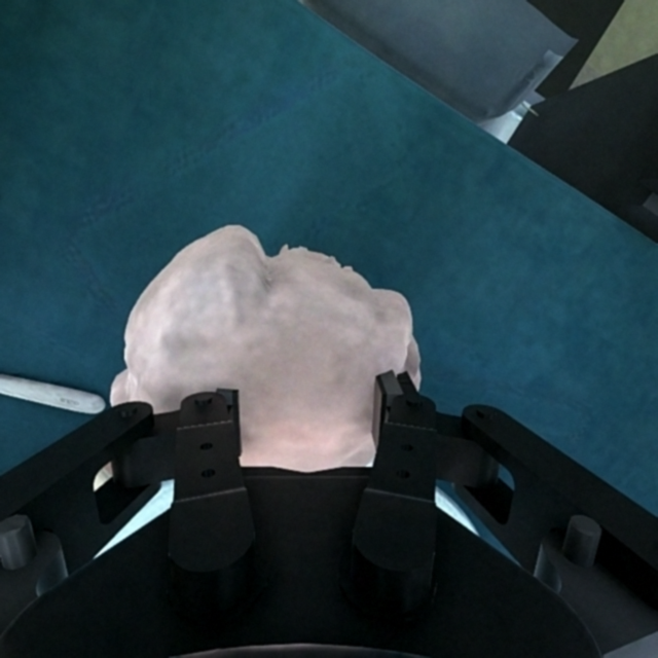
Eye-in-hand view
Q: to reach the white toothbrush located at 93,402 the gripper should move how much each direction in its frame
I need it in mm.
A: left by 156, then down by 72, then forward by 122
